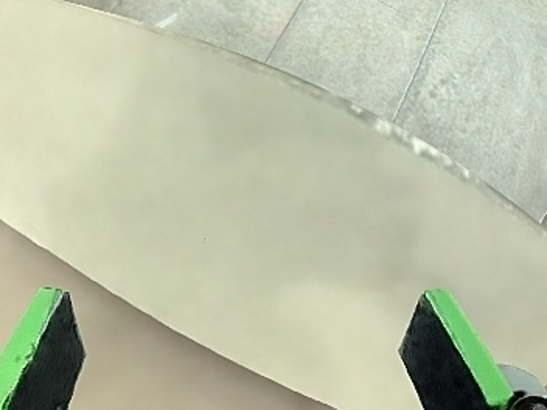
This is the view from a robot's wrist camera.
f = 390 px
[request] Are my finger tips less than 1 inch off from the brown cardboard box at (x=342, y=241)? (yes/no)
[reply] no
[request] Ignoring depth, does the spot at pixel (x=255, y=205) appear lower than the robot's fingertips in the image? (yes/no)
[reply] No.
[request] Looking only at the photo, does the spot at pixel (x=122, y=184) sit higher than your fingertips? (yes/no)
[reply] Yes.
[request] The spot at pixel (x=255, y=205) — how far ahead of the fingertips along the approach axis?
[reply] Close to 5.5 centimetres.
